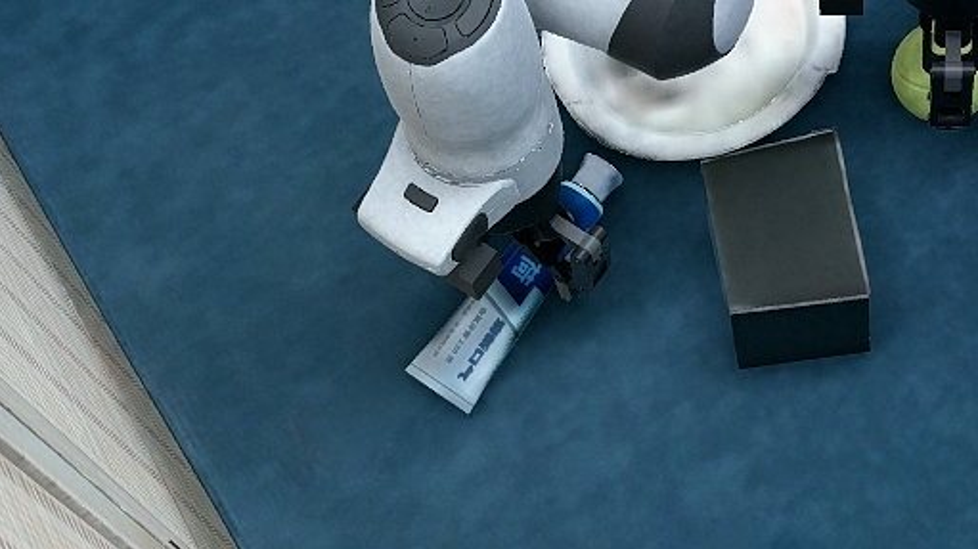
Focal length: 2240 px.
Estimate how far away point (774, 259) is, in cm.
136.2
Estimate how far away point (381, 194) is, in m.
1.292
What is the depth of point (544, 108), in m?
1.255
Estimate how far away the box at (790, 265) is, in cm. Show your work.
True span ≈ 14.1 cm
Edges: (766, 145), (810, 359)
Span in the image = sqrt((810 - 766)^2 + (359 - 145)^2) = 218 px
Distance from the camera = focal length * true span / span in the image = 2240 * 14.1 / 218 = 144.9 cm
